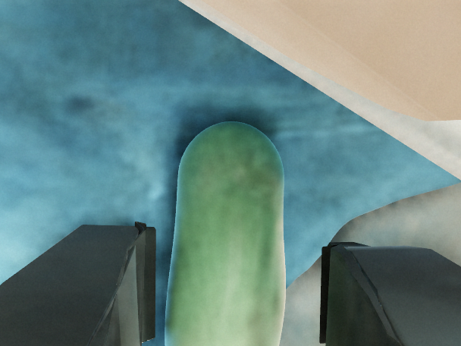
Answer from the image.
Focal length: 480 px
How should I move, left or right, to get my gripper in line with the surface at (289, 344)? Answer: right
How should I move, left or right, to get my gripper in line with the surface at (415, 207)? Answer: right
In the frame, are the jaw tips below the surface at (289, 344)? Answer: No.
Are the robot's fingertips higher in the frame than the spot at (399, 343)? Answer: Yes.
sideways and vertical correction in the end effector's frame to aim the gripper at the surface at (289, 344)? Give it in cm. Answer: Move 1.3 cm right and 2.9 cm down.
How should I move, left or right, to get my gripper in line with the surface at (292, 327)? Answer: right
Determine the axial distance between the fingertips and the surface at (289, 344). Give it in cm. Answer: Roughly 1.4 cm.
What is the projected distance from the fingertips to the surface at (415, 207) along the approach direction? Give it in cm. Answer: About 1.4 cm along the axis.
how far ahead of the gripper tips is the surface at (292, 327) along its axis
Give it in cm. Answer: 1.7 cm more.
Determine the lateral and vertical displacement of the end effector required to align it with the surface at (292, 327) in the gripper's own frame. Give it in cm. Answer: Go 1.4 cm right and 2.6 cm down.
